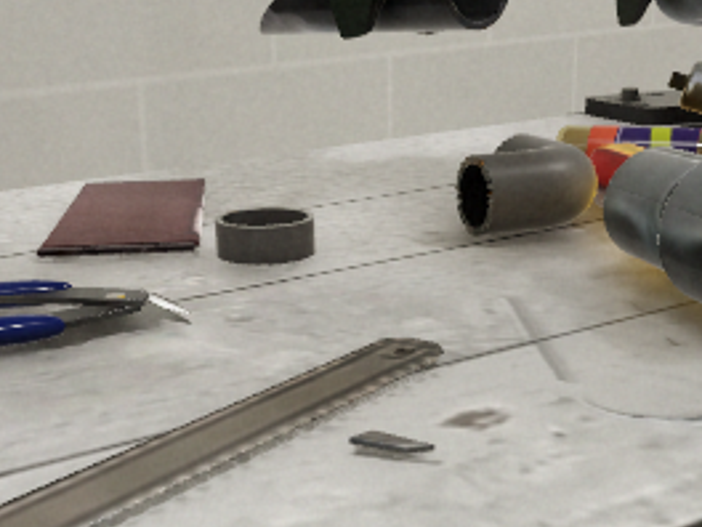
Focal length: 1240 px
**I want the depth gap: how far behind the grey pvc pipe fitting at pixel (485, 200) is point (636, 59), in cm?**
approximately 110.7 cm

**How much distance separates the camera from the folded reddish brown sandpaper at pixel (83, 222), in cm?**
approximately 44.9 cm

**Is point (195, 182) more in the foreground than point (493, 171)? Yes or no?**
no

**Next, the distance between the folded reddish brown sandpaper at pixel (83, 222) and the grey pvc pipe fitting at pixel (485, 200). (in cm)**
approximately 14.5 cm

